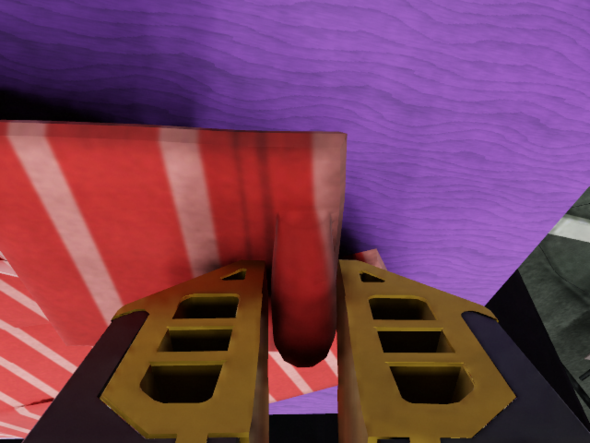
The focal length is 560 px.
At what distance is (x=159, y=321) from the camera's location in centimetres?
9.3

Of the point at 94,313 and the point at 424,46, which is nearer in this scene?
the point at 94,313

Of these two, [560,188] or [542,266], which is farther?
[542,266]

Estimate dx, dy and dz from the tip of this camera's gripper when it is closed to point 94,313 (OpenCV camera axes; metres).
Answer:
(-0.053, 0.010, 0.014)

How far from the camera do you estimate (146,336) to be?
3.49 inches

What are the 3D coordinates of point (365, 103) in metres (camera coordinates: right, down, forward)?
(0.026, -0.043, 0.202)

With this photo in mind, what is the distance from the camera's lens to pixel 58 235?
118 millimetres

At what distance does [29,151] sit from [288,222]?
0.048 m

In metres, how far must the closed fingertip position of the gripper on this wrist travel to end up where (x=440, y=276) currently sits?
0.181

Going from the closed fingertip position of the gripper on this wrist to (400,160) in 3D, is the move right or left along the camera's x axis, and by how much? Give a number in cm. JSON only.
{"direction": "right", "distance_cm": 4.1}

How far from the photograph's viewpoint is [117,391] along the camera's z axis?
0.074m

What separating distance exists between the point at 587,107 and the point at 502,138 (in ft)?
0.109

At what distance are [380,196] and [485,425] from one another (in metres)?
0.177

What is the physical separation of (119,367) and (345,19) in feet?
0.443

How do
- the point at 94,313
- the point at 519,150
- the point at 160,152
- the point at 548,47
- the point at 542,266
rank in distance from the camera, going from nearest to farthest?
the point at 160,152 → the point at 94,313 → the point at 548,47 → the point at 519,150 → the point at 542,266

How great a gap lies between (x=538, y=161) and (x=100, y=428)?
0.715 feet

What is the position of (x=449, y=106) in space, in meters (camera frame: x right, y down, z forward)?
(0.058, -0.043, 0.208)

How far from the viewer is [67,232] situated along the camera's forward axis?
0.117 metres

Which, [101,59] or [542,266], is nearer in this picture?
[101,59]

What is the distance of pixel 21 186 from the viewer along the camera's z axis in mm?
106

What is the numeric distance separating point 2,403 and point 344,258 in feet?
0.771

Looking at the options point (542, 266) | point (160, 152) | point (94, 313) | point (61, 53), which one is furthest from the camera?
point (542, 266)

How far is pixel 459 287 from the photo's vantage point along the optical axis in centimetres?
30.4

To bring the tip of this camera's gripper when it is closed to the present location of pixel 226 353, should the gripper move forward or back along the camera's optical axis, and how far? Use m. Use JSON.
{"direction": "back", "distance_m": 0.046}

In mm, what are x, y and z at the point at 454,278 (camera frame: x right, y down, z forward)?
(85, 30, 296)

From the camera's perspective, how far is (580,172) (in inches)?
9.65

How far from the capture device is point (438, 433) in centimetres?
6.6
